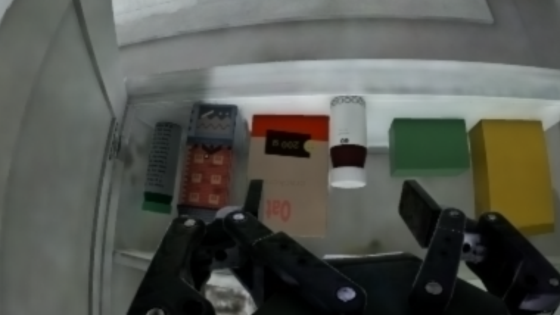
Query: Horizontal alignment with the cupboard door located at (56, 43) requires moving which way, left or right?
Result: left
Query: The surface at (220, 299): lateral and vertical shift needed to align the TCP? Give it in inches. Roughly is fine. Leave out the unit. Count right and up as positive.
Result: [-4, -9]
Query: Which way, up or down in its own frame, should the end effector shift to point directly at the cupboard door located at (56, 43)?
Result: up
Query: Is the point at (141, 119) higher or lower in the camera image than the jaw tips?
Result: higher
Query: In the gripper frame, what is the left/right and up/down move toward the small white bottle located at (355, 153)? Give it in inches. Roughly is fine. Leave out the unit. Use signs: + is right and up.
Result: [+2, -2]
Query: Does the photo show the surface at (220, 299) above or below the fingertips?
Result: below
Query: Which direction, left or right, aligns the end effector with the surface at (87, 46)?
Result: left
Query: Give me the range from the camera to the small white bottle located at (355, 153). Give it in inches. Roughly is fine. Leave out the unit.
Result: 14
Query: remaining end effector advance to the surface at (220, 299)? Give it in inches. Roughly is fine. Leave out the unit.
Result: 5
